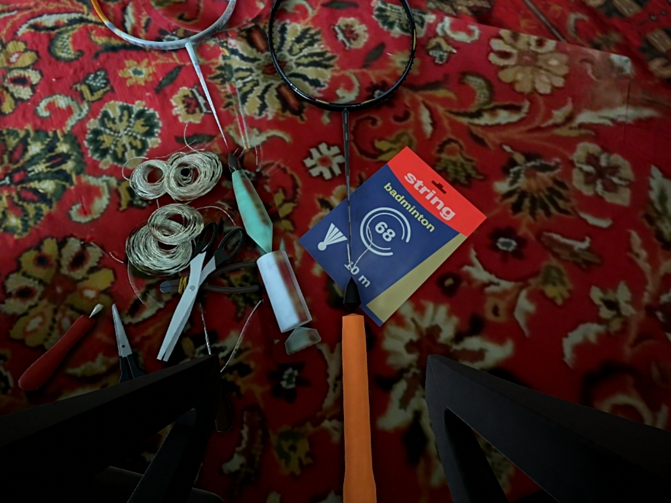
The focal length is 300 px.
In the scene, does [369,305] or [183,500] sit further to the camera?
[369,305]

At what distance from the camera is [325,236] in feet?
1.101

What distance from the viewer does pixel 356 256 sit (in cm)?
33.1

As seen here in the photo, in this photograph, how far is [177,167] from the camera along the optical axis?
0.330 metres

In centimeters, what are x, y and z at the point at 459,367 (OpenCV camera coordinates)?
(2.8, 2.6, 6.8)

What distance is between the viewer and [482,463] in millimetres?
65

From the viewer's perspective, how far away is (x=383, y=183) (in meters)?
0.353

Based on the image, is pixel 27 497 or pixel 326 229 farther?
pixel 326 229

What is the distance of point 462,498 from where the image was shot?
6.2 cm

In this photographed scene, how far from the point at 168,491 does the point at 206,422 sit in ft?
0.054

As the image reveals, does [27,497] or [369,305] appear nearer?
[27,497]

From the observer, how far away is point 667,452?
0.100 ft

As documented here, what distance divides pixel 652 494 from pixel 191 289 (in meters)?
0.331

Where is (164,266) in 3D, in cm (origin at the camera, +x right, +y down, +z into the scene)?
(-18.3, 1.6, 32.0)

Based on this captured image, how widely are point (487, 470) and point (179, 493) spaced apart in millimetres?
66

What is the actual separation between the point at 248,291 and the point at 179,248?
90 mm

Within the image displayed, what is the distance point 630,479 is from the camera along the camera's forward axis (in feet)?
0.094
